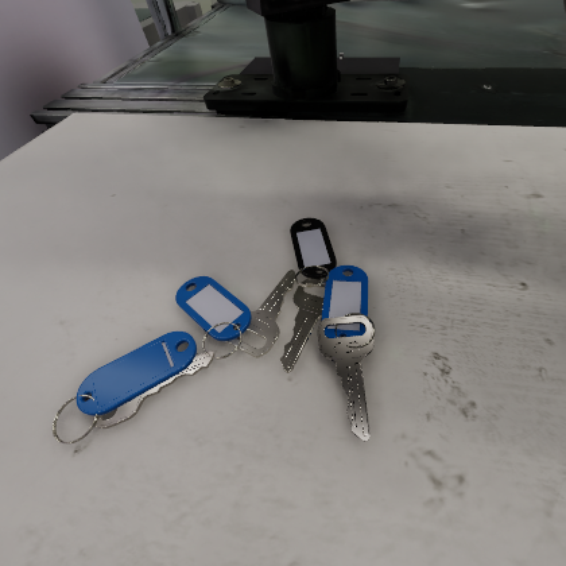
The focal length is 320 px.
Estimate the distance from the camera to the key at (336, 320). Report lengths in cm. -> 14.3
Range to the spot at pixel (183, 22) (cm)? -> 70.5
Is it the case that the spot at pixel (380, 14) lies farther from the camera than the spot at pixel (142, 70)? Write 1 for yes and 0 for no. -> 1
If I'm looking through this camera, how far away is the spot at pixel (489, 24) (cm)? -> 41.9
